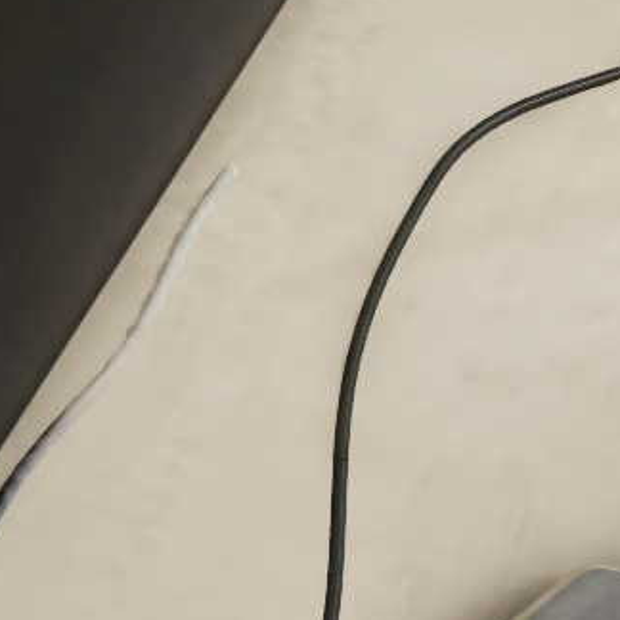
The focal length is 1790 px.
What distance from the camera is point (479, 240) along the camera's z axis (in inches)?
14.35

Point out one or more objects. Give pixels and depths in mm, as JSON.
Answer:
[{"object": "thin black wire", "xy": [356, 354], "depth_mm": 347}]

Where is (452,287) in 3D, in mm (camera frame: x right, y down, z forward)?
(28, -4, 358)

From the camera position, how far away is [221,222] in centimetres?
37.1

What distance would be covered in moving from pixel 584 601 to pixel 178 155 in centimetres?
13.4

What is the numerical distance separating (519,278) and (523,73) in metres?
0.056

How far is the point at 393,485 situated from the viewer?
332 mm

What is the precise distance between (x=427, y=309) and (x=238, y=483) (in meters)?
0.053

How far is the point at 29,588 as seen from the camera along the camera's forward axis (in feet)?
1.062

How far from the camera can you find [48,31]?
29.9 cm

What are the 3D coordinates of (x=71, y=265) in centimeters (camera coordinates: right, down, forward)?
(-4.5, -0.9, 33.8)

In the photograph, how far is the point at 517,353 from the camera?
34.8cm

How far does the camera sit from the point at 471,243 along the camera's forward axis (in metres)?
0.364

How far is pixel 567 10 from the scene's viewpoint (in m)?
0.401

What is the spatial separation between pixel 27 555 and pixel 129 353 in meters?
0.046
